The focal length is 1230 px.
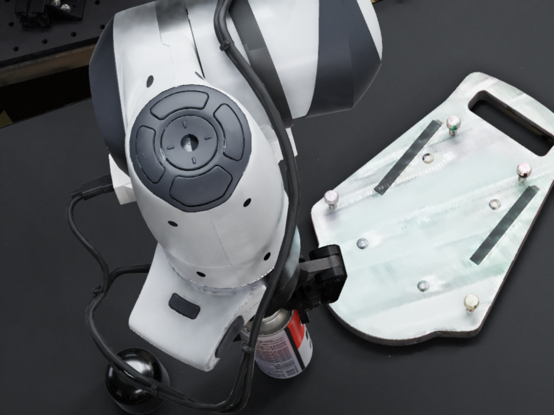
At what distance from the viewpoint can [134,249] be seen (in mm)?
1172

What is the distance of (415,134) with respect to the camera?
1165mm

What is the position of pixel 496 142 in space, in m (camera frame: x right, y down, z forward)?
(0.205, -0.061, 1.154)

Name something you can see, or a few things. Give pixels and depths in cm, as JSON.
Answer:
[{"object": "pale board", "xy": [460, 234], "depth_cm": 112.3}]

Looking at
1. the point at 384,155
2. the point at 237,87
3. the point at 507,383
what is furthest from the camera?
the point at 384,155

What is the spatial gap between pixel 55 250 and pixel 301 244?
0.774 feet

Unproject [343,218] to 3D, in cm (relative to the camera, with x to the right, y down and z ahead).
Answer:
(6.2, 1.0, 114.1)

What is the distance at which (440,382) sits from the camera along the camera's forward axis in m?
1.095

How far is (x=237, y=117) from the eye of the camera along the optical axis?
0.687 m

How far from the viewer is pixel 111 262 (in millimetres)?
1170

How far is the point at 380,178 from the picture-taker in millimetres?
1152

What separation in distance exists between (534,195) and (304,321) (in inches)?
10.71

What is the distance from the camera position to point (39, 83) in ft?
5.702

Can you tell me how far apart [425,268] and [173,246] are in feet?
1.435

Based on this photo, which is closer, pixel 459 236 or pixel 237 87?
pixel 237 87

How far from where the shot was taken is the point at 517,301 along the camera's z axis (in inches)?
43.92

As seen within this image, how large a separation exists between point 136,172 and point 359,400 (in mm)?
479
